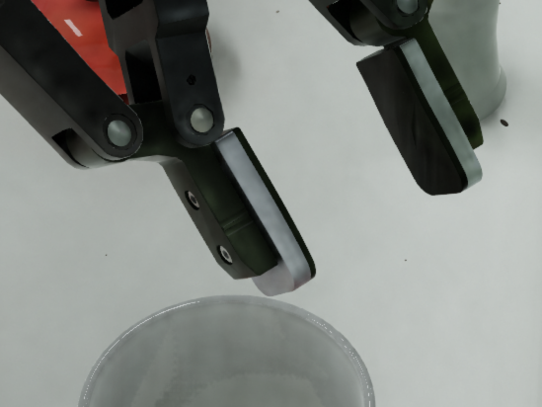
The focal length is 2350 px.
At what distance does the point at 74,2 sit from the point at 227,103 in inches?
2.62

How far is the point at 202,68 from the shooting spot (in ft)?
1.697

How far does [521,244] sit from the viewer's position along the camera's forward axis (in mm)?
803

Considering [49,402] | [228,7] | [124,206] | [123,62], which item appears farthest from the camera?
[228,7]

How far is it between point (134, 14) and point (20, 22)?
0.030 metres

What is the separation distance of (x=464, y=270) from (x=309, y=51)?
121 millimetres

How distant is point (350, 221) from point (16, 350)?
124 millimetres

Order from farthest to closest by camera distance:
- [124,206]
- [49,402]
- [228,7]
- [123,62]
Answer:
1. [228,7]
2. [124,206]
3. [49,402]
4. [123,62]

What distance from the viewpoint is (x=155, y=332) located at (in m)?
0.665

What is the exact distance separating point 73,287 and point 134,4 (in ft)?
0.899

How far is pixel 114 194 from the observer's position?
829 mm

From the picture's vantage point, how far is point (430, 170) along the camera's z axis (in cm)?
55.1

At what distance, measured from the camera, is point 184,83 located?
51.5 cm

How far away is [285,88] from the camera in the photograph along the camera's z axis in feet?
2.822

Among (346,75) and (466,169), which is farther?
(346,75)

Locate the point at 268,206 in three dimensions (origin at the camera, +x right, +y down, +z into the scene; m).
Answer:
(-0.001, 0.001, 0.521)

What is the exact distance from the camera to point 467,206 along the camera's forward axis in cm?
81.6

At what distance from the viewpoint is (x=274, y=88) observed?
86.0 centimetres

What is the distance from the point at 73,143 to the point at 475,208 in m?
0.317

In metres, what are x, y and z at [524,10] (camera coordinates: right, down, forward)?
(0.095, -0.073, 0.882)

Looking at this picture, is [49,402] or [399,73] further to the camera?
[49,402]

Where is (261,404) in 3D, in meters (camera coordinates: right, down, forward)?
(-0.003, 0.059, 0.698)
